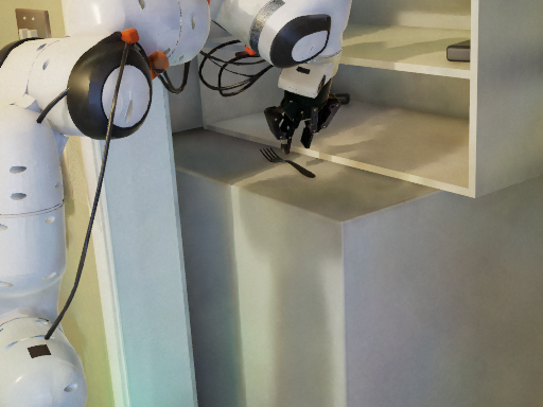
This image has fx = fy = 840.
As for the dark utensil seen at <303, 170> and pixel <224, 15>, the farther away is the dark utensil seen at <303, 170>.
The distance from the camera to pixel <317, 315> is 1.33 meters.
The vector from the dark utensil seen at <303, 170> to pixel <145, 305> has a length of 0.37 meters.
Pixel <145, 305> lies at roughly 1.34 meters from the camera.
